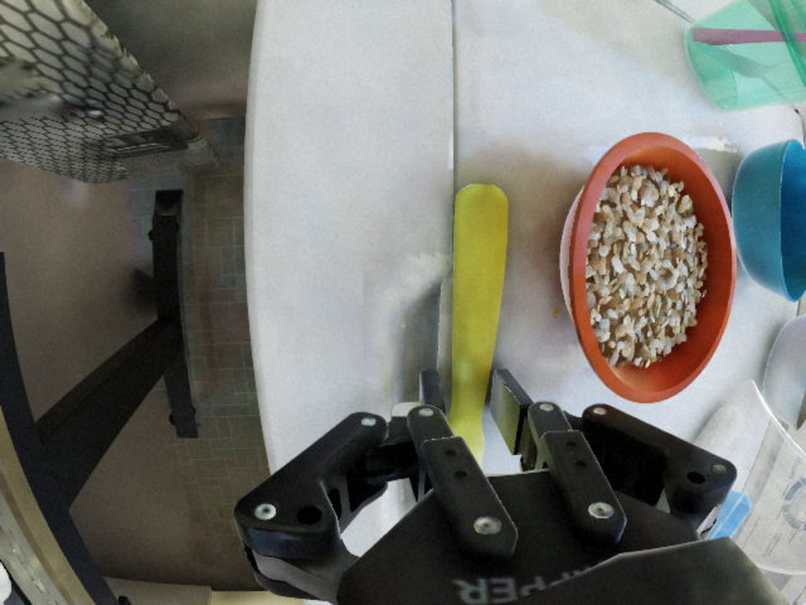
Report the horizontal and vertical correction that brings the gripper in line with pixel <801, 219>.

28.6cm to the right and 9.8cm up

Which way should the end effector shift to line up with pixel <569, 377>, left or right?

Right

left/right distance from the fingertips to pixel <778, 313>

32.4cm to the right

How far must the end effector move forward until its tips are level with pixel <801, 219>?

Approx. 3.1cm

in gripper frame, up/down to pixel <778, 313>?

1.3cm up

